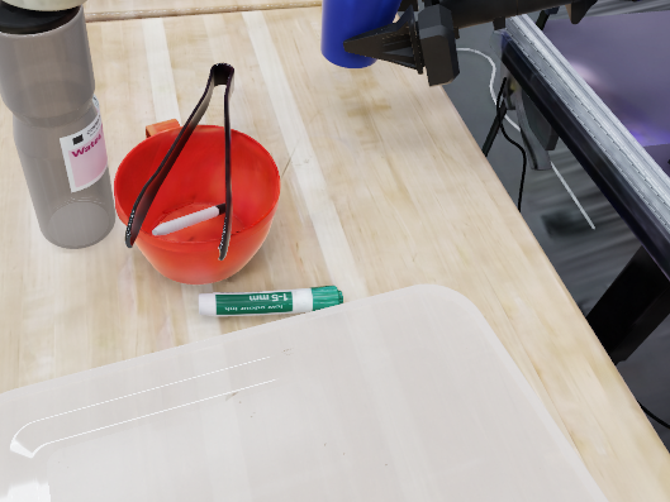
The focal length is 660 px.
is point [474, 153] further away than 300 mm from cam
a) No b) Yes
b
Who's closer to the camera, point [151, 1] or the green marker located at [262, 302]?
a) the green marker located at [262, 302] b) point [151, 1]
a
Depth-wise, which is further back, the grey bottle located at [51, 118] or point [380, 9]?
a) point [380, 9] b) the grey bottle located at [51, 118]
a
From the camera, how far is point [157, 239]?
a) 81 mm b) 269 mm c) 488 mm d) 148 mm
c
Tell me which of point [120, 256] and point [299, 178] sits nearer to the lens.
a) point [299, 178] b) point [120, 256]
b
